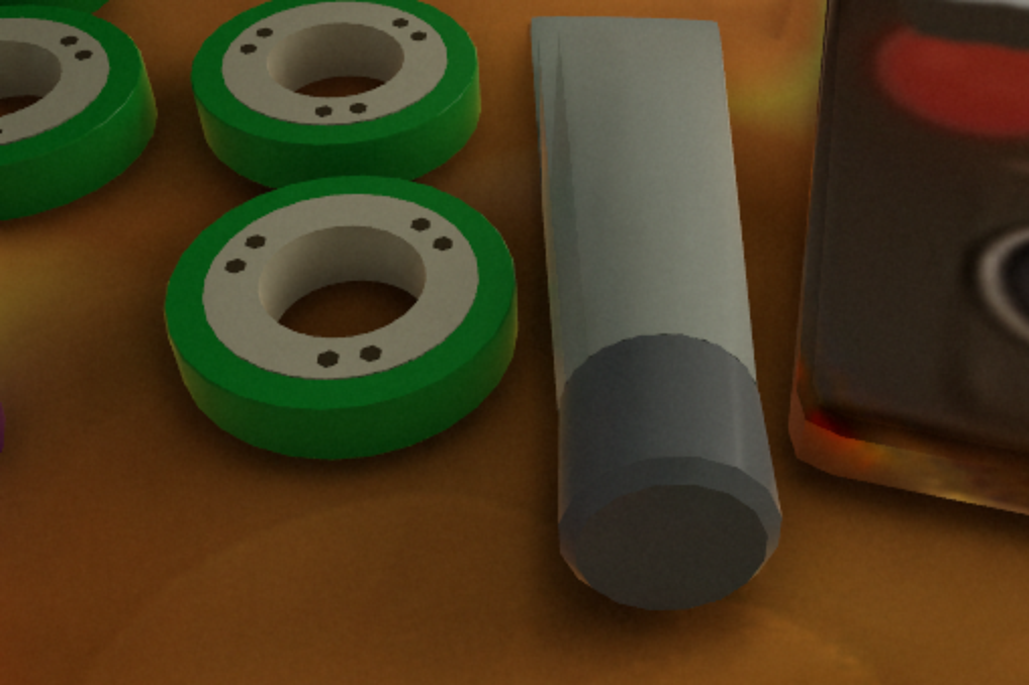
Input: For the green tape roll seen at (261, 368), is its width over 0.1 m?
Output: nope
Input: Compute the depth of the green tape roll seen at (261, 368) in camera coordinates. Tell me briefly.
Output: Roughly 0.168 m.
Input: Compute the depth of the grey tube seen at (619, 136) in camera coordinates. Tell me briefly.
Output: 0.204 m or so.
